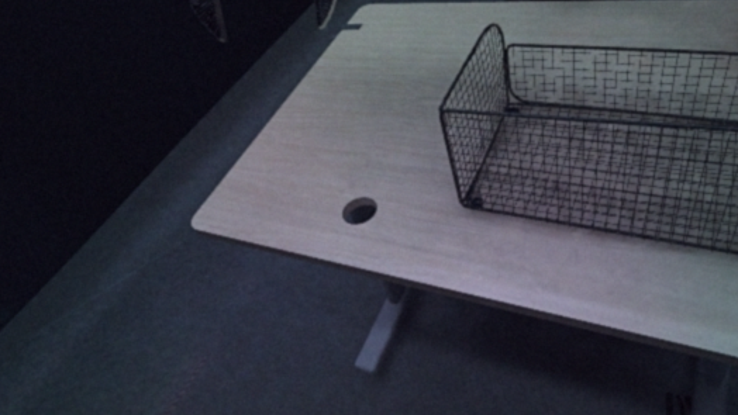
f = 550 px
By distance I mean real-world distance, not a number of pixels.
What is the distance between the spot at pixel x=516, y=104 and the spot at pixel x=303, y=256, measured point to point?
365 millimeters
Out of the spot at pixel x=378, y=355 and the spot at pixel x=321, y=259, which one is the farther away?
the spot at pixel x=378, y=355
Give the depth of the spot at pixel x=521, y=217 relative to the camera.
637 millimeters
Please tell me the depth of the spot at pixel x=303, y=256 as seen from the camera.
709 millimeters
How far into the scene is the spot at pixel x=473, y=200, counting from the camera?
650 millimeters
